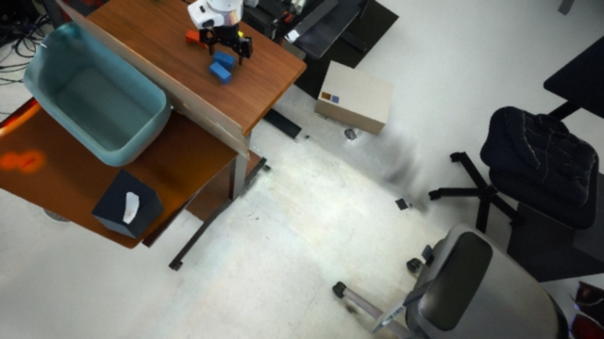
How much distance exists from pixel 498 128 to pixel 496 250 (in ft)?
1.833

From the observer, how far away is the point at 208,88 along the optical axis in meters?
1.046

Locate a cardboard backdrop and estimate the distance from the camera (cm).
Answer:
[199,109], 95.3 cm

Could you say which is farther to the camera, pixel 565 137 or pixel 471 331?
pixel 565 137

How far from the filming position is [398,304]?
106.1cm

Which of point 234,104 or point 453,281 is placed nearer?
point 453,281

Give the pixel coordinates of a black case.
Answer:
(113,210)

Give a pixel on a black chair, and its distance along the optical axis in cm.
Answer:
(547, 204), 143.3 cm

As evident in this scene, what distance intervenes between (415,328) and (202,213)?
0.973m

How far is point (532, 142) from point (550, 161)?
10.0 centimetres

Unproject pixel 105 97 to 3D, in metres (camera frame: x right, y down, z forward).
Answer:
(-0.610, -0.224, 1.118)

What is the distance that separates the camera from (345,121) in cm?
197.2

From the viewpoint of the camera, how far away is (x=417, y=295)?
0.977m

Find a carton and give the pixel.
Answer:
[367, 94]

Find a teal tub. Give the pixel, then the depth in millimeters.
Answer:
(109, 114), 1098 millimeters

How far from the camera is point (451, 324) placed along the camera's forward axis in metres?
0.849

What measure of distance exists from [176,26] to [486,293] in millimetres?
1278

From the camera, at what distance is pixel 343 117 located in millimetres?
1948

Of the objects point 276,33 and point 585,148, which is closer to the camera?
point 276,33

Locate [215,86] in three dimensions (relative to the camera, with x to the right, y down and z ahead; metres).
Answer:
(-0.253, -0.244, 1.055)

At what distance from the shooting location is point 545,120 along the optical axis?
1563 millimetres

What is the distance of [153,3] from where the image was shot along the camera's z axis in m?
1.133

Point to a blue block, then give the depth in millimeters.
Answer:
[223,57], 1065 millimeters
